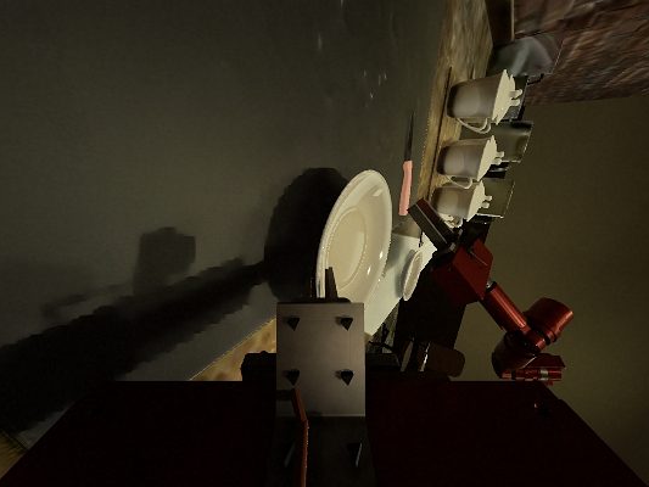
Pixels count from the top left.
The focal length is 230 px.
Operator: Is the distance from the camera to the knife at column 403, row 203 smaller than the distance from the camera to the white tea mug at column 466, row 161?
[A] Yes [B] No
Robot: [A] Yes
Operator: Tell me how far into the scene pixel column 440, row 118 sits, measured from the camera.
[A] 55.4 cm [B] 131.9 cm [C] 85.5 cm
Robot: [A] 55.4 cm
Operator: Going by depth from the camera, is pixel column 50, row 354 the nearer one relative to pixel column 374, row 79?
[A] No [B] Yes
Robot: [B] Yes
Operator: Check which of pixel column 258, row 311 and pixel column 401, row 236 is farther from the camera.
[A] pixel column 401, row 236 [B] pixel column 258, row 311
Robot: [A] pixel column 401, row 236
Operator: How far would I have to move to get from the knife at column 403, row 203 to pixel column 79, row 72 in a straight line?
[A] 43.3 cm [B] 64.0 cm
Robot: [A] 43.3 cm
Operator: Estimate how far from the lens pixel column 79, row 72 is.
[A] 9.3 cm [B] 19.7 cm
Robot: [A] 9.3 cm
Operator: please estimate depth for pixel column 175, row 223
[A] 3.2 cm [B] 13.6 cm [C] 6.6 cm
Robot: [B] 13.6 cm
